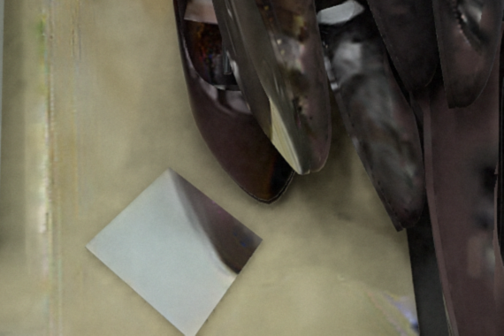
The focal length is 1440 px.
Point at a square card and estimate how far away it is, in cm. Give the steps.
Pixel: (175, 257)
Endpoints: (129, 204), (227, 290)
Size in pixels = sqrt((227 - 129)^2 + (290 - 204)^2) = 130 px
Real size: about 8.6 cm
Distance from the camera = focal length * real size / size in pixels = 1440 * 8.6 / 130 = 95.3 cm
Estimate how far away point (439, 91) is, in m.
0.88
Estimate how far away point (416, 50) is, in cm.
84.6
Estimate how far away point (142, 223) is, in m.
0.92
